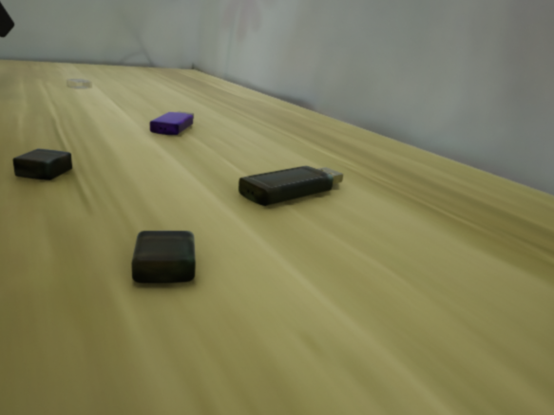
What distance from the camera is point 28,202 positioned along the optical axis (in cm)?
15.7

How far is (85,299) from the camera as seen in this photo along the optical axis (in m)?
0.11

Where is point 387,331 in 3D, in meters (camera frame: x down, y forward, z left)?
(0.031, 0.107, -0.028)

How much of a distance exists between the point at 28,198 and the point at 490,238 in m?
0.18

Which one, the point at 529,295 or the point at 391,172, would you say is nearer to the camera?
the point at 529,295

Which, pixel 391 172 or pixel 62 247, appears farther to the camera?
pixel 391 172

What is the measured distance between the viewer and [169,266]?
114 millimetres

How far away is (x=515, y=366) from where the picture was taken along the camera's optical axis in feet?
0.33

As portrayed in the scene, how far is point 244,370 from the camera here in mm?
90

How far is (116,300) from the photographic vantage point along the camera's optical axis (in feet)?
0.36

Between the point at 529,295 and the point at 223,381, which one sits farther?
the point at 529,295

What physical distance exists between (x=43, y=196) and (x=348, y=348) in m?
0.13

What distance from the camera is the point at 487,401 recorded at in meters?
0.09

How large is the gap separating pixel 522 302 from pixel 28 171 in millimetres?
188

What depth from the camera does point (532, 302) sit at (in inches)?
4.99

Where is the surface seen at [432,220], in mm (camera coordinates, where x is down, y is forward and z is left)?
(6, 180, -65)

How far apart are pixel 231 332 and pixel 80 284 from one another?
44mm

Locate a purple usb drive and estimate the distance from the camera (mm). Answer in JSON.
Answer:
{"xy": [170, 122], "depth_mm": 271}

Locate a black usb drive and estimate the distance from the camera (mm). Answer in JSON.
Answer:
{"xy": [294, 179], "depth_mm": 187}
